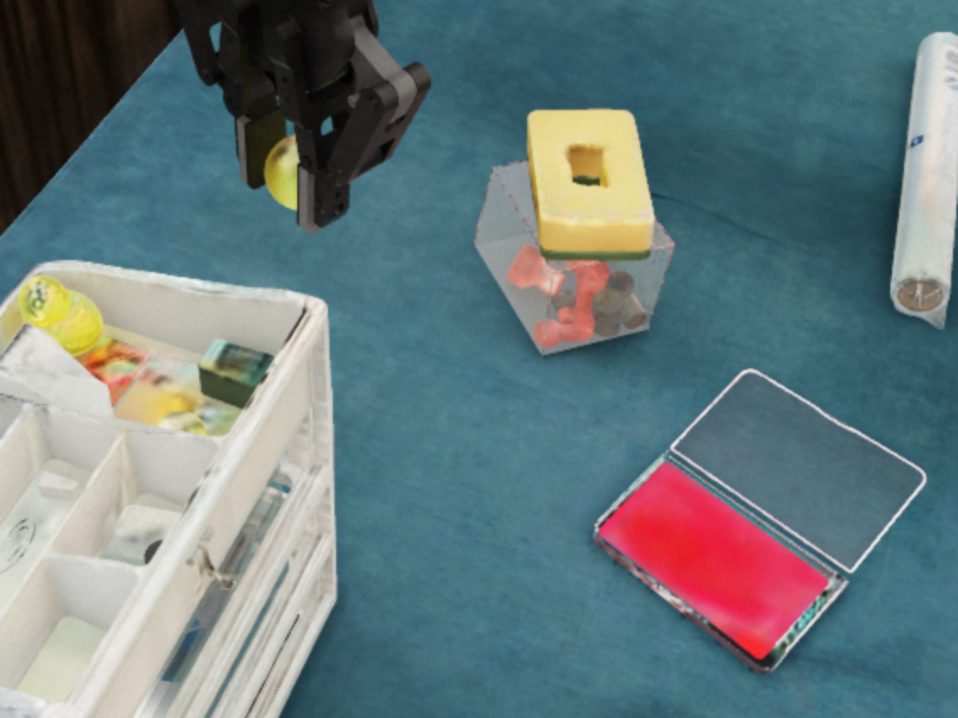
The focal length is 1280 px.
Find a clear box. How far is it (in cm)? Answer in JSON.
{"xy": [587, 291], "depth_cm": 81.8}
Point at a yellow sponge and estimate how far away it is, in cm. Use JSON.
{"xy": [604, 212], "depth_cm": 78.2}
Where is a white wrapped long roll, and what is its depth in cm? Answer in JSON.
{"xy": [940, 129], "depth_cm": 96.3}
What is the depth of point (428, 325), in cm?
87.0
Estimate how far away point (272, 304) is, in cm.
55.6
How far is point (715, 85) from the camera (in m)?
1.050
